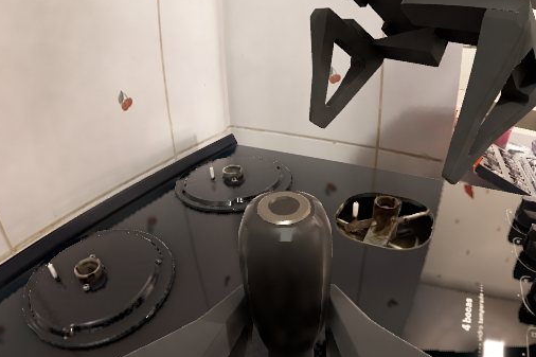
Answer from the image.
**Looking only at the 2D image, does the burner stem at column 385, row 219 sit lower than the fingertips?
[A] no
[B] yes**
[A] no

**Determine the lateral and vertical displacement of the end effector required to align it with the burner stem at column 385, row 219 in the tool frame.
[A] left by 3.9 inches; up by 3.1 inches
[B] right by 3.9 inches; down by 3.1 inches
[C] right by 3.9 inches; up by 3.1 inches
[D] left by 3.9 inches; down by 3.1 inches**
[B] right by 3.9 inches; down by 3.1 inches

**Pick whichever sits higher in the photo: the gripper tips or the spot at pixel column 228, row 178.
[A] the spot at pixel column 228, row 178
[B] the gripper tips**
[A] the spot at pixel column 228, row 178

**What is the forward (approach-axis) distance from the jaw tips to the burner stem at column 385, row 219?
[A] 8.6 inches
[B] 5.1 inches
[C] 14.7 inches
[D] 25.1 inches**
[A] 8.6 inches

